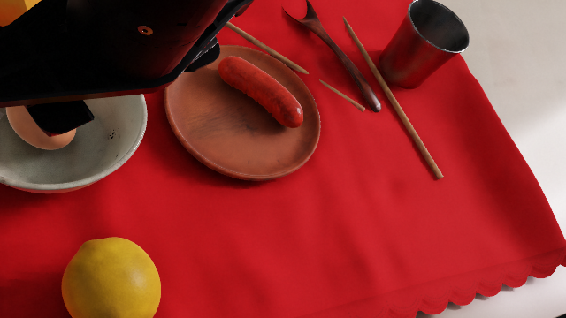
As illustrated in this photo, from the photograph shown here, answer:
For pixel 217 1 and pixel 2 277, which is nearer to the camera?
pixel 217 1

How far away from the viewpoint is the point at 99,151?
36.5cm

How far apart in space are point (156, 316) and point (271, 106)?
20.6 centimetres

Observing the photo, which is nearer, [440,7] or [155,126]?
[155,126]

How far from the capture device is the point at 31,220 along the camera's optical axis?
0.326 metres

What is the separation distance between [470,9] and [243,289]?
1.884ft

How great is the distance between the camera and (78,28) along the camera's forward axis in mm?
200

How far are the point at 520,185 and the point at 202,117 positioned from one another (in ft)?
1.130

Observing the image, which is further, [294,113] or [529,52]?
[529,52]

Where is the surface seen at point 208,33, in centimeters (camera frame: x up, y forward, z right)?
(6.9, 25.4, -4.1)

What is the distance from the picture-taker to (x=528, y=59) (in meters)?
0.692

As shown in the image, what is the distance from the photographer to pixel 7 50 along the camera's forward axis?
197mm

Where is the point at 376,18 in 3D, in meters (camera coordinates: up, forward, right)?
(0.177, 0.584, 0.118)

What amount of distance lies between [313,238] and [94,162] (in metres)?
0.190

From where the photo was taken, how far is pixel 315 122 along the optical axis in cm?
45.3

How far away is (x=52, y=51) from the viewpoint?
202 millimetres

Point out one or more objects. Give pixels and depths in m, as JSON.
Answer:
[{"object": "sausage", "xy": [256, 82], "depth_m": 0.427}, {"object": "silver metal cup", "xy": [409, 63], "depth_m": 0.508}, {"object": "wooden chopstick", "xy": [417, 142], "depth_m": 0.503}]

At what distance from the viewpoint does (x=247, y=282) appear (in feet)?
1.171
